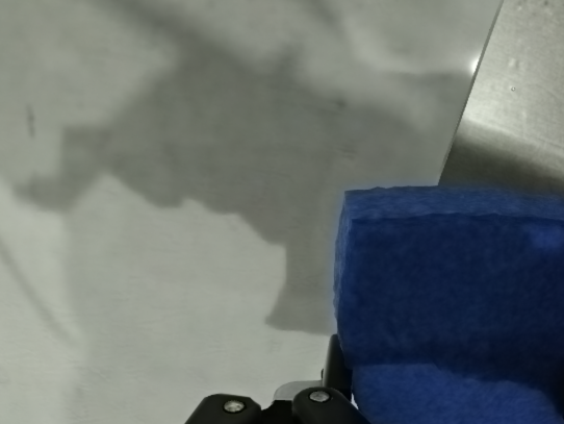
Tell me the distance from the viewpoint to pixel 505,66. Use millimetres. About 403 mm.
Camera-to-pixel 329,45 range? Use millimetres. About 183 mm.
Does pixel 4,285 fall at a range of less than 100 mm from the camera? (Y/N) N.
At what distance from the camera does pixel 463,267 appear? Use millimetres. About 118 mm.
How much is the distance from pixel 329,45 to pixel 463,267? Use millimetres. About 98 mm.
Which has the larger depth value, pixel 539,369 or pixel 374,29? Pixel 374,29.
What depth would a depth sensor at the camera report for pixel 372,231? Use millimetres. About 116 mm.
